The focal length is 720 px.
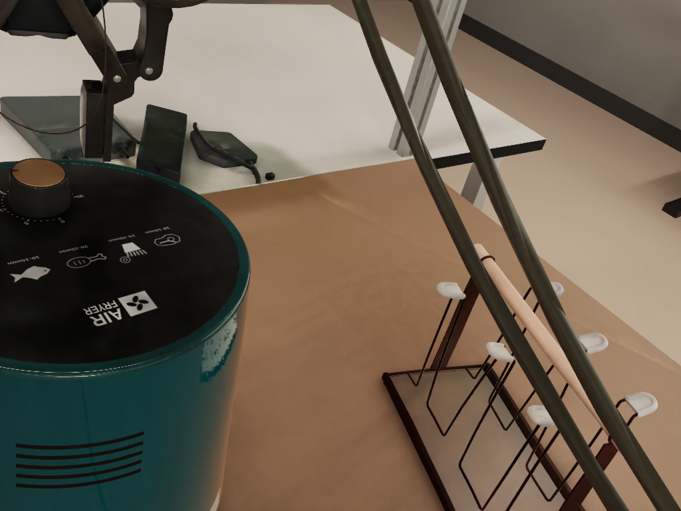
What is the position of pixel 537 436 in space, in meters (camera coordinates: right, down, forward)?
(0.211, 0.195, 0.768)

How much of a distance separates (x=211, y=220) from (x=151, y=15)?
0.468 feet

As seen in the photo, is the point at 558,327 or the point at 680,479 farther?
the point at 680,479

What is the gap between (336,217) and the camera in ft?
3.398

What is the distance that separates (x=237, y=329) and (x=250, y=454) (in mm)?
264

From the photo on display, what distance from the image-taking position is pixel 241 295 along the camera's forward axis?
436mm

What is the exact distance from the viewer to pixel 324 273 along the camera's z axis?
3.015ft

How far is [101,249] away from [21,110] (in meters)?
0.709

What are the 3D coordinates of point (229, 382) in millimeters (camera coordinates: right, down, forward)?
(-72, 82, 465)

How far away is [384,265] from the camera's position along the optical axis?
965 mm

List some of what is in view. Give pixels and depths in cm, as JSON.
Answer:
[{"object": "cup rack", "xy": [471, 454], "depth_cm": 72.5}]

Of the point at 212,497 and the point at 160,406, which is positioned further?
the point at 212,497

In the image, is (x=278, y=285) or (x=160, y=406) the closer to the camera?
(x=160, y=406)

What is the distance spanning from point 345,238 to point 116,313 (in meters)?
0.613

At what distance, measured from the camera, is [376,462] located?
0.691 m

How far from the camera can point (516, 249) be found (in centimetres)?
15.6

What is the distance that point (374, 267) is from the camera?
0.955 metres

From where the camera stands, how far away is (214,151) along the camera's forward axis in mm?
1084
